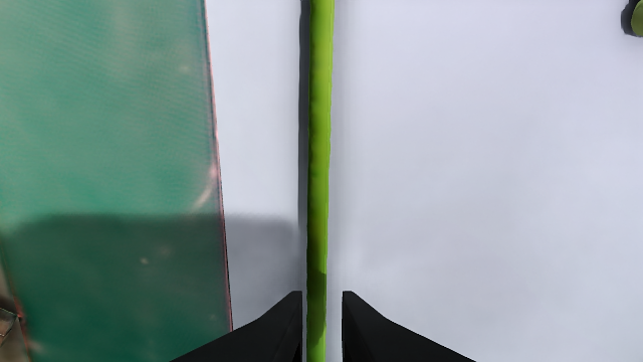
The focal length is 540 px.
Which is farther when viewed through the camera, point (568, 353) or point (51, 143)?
point (568, 353)

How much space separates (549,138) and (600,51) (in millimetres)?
25

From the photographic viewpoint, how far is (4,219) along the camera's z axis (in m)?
0.156

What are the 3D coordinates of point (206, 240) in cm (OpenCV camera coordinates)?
(-3.4, 1.7, 15.8)

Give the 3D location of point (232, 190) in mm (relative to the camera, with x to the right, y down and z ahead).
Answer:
(-25, 3, 152)

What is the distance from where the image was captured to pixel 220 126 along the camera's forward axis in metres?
0.145

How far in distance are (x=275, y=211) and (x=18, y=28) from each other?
0.266 ft

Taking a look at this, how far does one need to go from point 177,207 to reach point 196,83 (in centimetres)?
3.6

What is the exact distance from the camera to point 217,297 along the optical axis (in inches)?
6.49

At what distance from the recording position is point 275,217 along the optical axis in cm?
15.5

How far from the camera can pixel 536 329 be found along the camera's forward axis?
0.167m

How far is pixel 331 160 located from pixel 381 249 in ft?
0.102

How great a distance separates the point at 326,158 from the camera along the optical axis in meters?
0.141

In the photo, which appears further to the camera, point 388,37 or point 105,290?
point 105,290

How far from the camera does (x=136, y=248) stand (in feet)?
0.523

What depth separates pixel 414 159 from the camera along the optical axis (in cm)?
14.8

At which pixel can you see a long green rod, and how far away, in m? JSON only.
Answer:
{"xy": [313, 327], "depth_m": 0.159}
